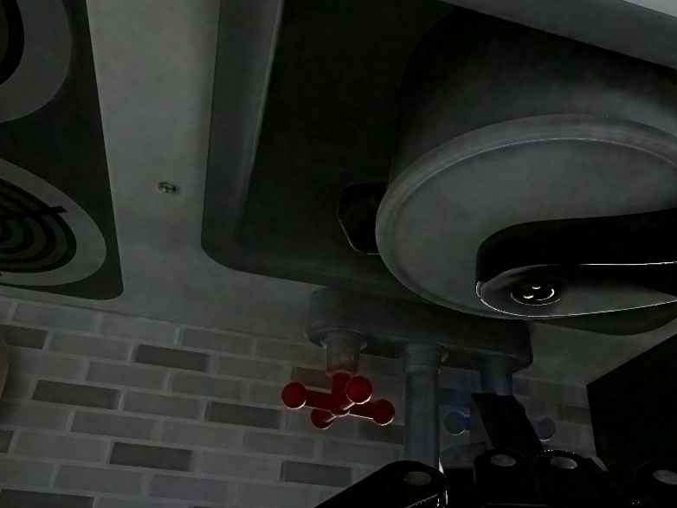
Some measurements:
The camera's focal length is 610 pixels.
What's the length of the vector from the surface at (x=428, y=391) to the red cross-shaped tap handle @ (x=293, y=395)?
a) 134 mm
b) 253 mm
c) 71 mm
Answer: c)
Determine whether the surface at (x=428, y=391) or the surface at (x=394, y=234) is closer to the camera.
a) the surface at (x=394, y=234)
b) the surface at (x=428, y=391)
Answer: a)
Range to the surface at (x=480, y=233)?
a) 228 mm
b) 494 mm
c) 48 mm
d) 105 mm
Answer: a)
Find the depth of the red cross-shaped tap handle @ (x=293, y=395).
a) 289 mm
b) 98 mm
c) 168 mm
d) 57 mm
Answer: a)
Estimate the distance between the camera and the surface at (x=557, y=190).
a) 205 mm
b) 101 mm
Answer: a)
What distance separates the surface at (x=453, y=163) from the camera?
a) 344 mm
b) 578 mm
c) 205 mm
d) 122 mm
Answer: c)
